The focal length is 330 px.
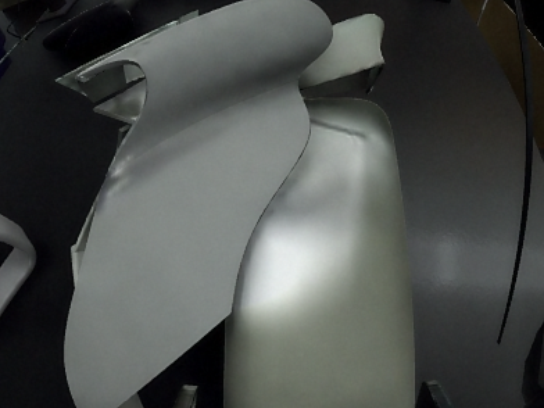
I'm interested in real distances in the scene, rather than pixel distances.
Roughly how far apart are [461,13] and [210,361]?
0.44 meters

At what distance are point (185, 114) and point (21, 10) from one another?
60.62 inches

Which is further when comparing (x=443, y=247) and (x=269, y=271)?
(x=443, y=247)

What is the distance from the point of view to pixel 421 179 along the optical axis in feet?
0.67

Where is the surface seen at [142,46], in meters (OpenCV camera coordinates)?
(-0.043, -0.052, 0.094)

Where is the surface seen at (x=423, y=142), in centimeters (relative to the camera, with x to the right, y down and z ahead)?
(10.9, -4.6, 21.7)

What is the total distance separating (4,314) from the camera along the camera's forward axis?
172 millimetres

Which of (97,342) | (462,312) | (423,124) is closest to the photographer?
(97,342)

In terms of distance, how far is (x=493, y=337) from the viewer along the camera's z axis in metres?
0.15

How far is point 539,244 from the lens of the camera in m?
0.18

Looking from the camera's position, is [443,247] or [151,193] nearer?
[151,193]

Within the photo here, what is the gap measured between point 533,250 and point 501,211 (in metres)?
0.04

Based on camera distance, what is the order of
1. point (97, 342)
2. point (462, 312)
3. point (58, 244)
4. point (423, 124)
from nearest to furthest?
point (97, 342)
point (462, 312)
point (58, 244)
point (423, 124)

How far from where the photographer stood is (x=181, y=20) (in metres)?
0.13

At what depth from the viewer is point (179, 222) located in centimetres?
10.0

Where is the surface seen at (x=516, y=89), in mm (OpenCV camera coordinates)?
(857, -423, 884)

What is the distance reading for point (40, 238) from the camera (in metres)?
0.20

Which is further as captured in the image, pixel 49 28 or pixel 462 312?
pixel 49 28

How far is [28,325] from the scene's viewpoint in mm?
169

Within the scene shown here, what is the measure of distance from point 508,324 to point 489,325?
16mm

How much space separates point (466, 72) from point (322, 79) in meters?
0.22

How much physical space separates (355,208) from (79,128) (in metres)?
0.24

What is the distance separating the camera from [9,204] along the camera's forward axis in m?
0.21
